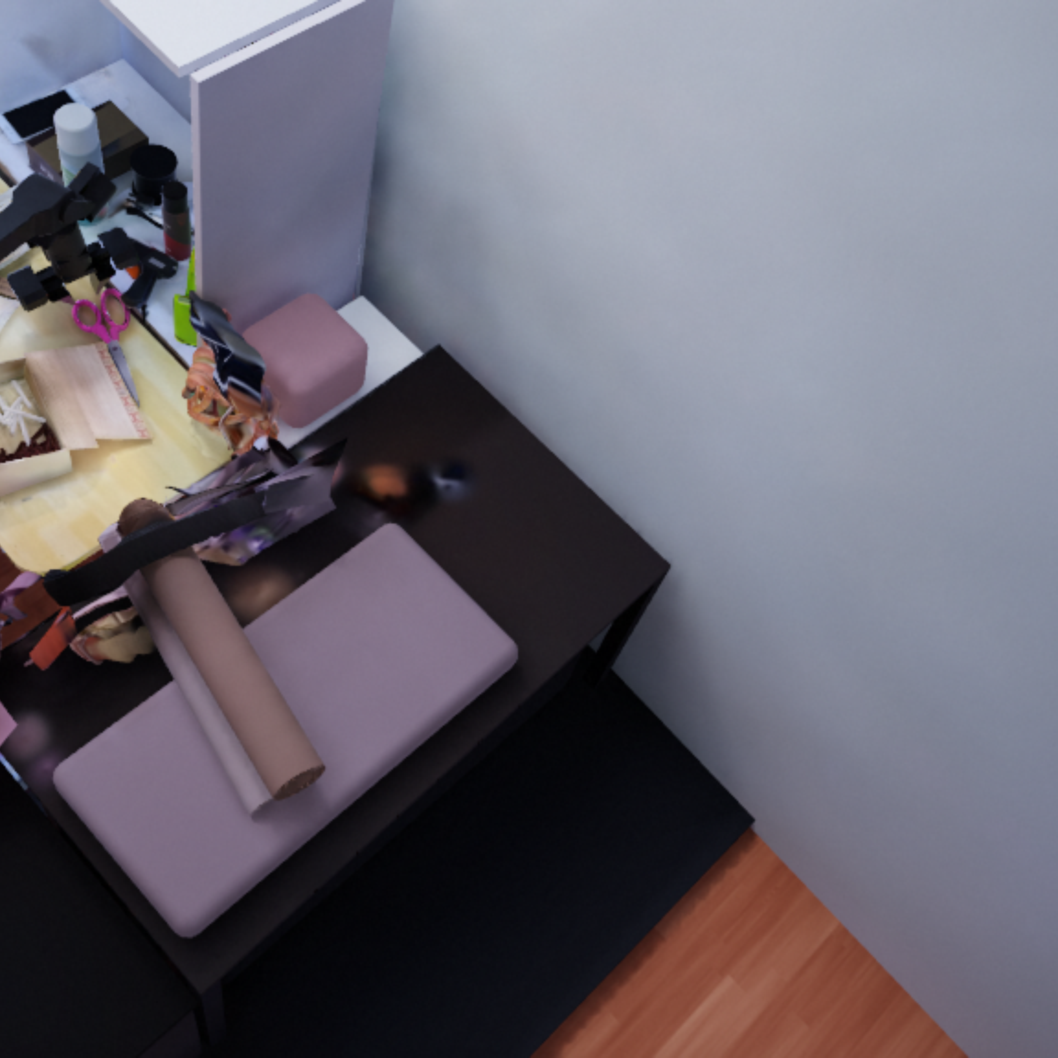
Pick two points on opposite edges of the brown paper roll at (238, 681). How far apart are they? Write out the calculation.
Actual size: about 35.3 cm
Opposite edges: (163, 556), (303, 789)
Apparent size = sqrt((303 - 163)^2 + (789 - 556)^2) = 272 px
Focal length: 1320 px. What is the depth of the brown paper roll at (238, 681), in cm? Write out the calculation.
Depth = focal length * actual size / apparent size = 1320 * 35.3 / 272 = 171.3 cm
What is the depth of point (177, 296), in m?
1.988
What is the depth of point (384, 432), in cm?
206.1
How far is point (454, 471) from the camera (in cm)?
204.8
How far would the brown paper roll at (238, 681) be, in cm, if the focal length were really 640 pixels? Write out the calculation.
Depth = focal length * actual size / apparent size = 640 * 35.3 / 272 = 83.1 cm
